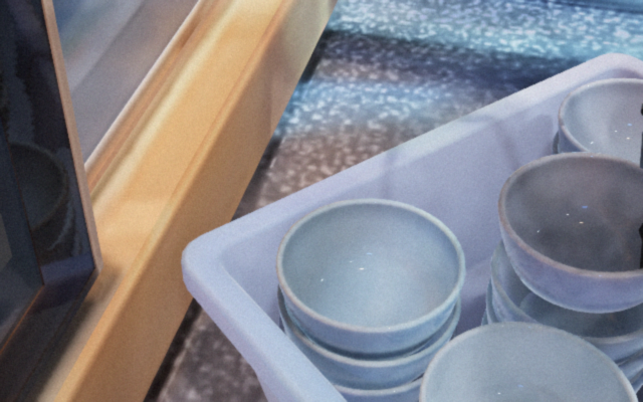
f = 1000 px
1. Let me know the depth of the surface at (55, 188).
Approximately 462 millimetres
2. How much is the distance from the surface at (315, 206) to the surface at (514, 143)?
Approximately 182 millimetres
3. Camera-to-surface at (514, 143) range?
Approximately 755 millimetres
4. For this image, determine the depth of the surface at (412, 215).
Approximately 633 millimetres
